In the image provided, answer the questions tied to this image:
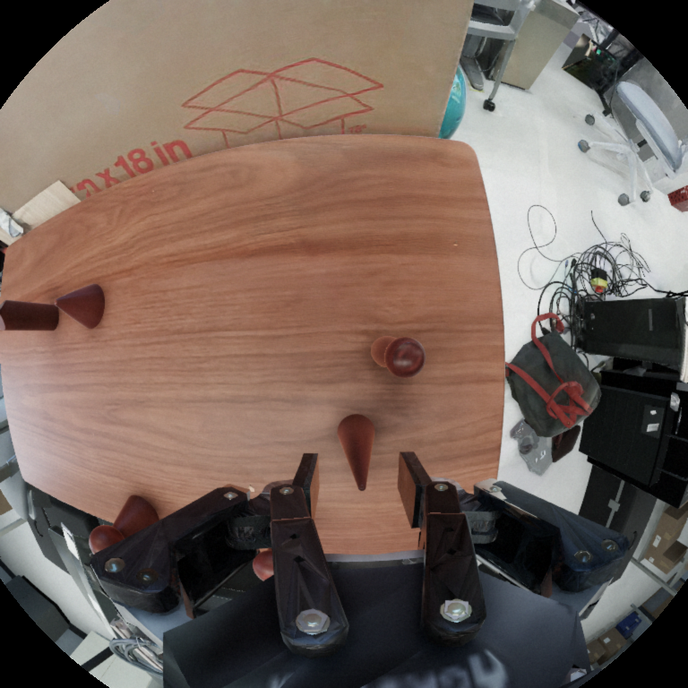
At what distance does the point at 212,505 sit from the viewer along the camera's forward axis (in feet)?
0.240

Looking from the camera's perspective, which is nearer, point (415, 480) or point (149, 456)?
point (415, 480)

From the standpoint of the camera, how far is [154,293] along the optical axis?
18.3cm

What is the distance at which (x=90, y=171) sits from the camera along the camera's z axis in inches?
6.61

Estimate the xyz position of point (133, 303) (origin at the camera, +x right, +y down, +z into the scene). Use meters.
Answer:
(-0.166, -0.032, 0.183)

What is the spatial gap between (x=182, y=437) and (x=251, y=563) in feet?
1.080

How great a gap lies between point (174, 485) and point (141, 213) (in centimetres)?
22.8

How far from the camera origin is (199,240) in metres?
0.182

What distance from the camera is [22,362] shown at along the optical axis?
185 mm

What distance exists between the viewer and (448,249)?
182 millimetres

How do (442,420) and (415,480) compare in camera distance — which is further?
(442,420)

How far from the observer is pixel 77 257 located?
0.183 m

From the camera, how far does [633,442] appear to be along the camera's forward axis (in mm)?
618

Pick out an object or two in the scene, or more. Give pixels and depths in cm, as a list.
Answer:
- white chair (622, 198): 86.8 cm
- grey chair (486, 103): 85.1 cm
- tall thin brown cone (357, 457): 13.1 cm
- rucksack (537, 370): 85.3 cm
- tall brown cylinder (24, 320): 13.9 cm
- short wide brown cone (90, 311): 17.0 cm

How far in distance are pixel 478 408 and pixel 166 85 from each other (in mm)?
331

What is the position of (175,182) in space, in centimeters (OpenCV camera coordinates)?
(-13.9, -13.3, 18.1)
